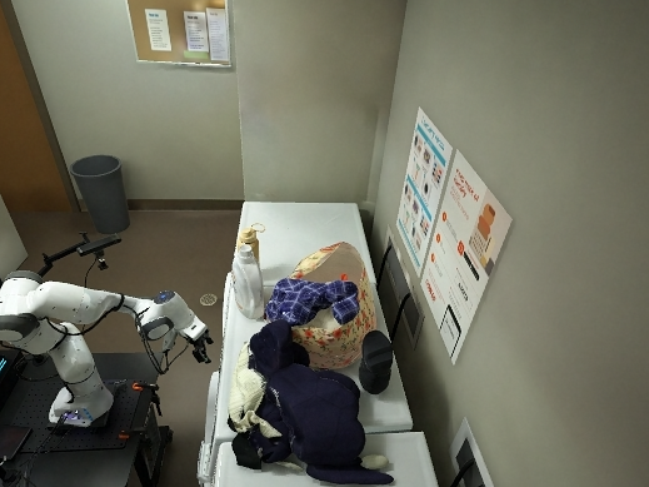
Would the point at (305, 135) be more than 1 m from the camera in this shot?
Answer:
yes
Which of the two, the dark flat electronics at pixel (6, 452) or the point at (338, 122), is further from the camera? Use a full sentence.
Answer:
Between the dark flat electronics at pixel (6, 452) and the point at (338, 122), the one lying at greater depth is the point at (338, 122).
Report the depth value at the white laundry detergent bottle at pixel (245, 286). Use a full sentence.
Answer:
The distance from the camera to the white laundry detergent bottle at pixel (245, 286) is 1.67 m.
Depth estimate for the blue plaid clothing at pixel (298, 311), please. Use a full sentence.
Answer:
The blue plaid clothing at pixel (298, 311) lies at roughly 1.51 m from the camera.
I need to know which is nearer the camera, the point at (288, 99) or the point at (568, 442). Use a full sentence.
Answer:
Of the two, the point at (288, 99) and the point at (568, 442), the one nearest the camera is the point at (568, 442).
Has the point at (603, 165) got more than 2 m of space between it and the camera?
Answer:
no
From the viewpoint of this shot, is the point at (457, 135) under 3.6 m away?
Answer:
yes
